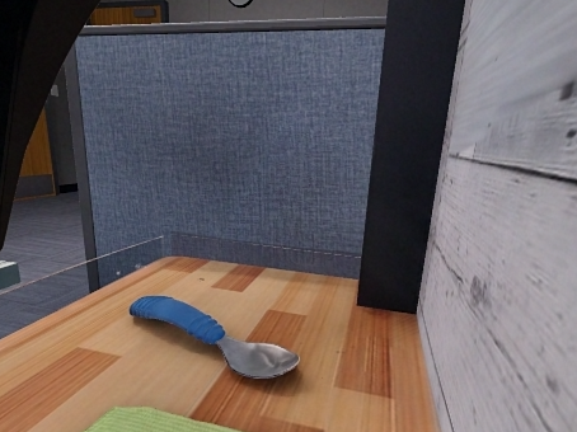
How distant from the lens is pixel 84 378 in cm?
17.9

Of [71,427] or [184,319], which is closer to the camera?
[71,427]

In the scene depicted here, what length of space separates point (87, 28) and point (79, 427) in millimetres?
407

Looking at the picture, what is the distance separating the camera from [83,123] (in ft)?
1.400

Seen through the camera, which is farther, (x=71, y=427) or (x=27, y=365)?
(x=27, y=365)

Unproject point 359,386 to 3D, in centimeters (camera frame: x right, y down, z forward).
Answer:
(3.7, 9.2, 18.2)

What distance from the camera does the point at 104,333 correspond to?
22.3cm

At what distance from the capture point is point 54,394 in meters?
0.167

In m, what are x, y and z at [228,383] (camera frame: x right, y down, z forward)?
(-0.032, 0.089, 0.180)

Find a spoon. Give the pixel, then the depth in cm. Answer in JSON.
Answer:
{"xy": [268, 355], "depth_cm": 20.2}

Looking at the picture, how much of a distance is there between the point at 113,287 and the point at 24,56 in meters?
0.225

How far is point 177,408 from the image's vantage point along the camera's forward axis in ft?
0.527

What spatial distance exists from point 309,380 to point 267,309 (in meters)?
0.087

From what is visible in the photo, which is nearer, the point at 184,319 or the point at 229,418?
the point at 229,418

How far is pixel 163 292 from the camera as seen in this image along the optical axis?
0.287 meters

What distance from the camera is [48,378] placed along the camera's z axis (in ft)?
0.585

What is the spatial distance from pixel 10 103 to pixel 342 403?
0.178 meters

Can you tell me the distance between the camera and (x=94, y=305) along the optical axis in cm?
26.0
